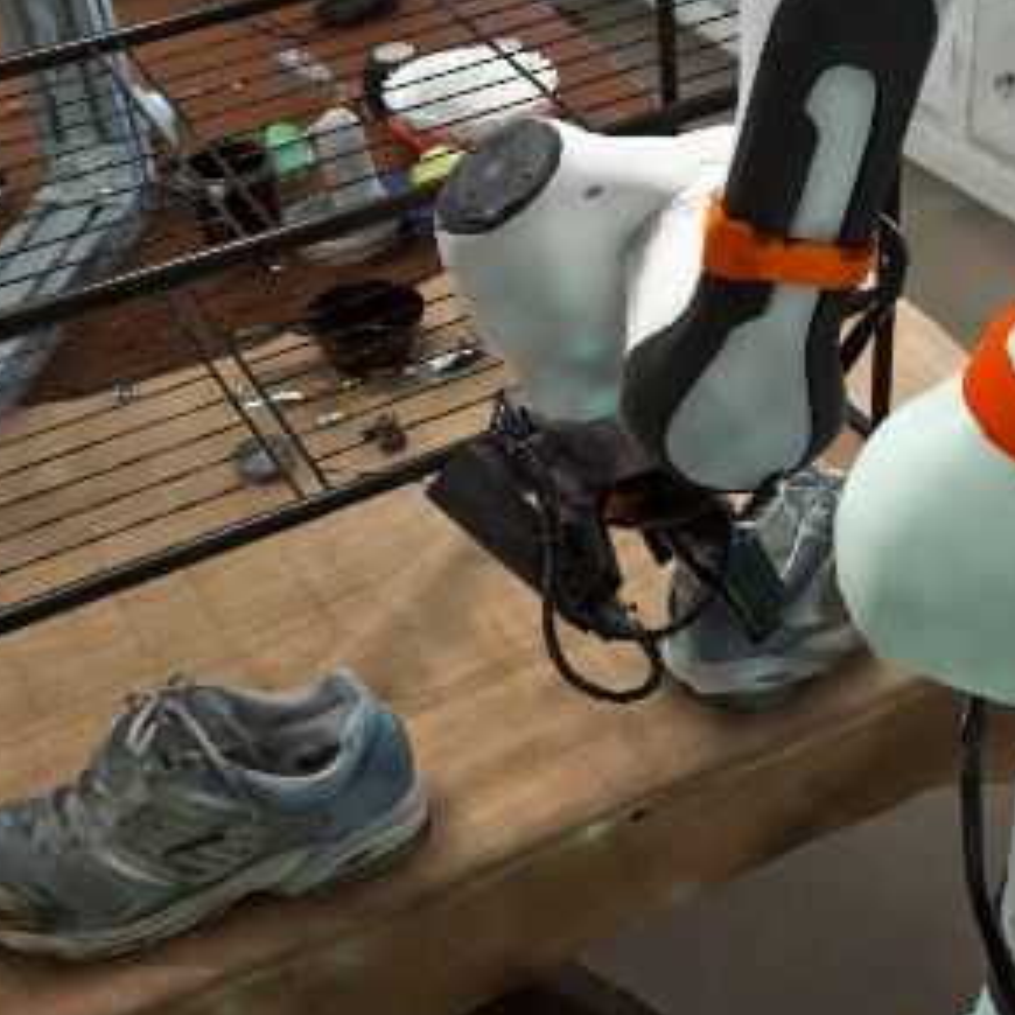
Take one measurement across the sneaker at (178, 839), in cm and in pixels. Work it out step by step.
True span: about 13.4 cm
Edges: (131, 689), (204, 923)
Apparent span = sqrt((204 - 131)^2 + (923 - 689)^2) = 245 px
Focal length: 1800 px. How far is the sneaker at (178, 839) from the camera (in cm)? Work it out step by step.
Distance from the camera = focal length * true span / apparent span = 1800 * 13.4 / 245 = 98.4 cm
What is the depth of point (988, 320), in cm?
282.0
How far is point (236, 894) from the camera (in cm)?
98.0
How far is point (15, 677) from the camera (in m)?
1.135
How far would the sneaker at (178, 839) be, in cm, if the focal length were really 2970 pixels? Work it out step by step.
Distance from the camera = focal length * true span / apparent span = 2970 * 13.4 / 245 = 162.4 cm
